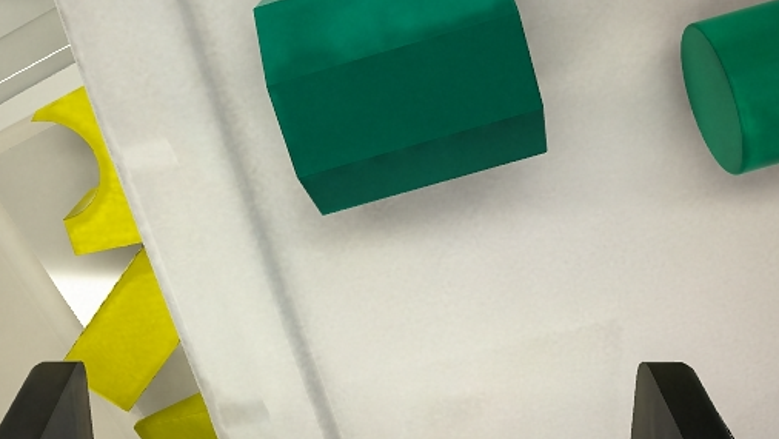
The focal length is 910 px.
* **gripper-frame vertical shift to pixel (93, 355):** Down by 101 millimetres.
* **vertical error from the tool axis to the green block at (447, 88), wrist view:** Up by 40 millimetres.
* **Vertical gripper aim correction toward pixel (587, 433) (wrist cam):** Down.
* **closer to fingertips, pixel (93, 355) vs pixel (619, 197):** Pixel (619, 197).
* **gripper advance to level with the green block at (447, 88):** 19 millimetres.
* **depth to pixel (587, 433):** 197 millimetres.
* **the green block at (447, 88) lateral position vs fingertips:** Right by 12 millimetres.
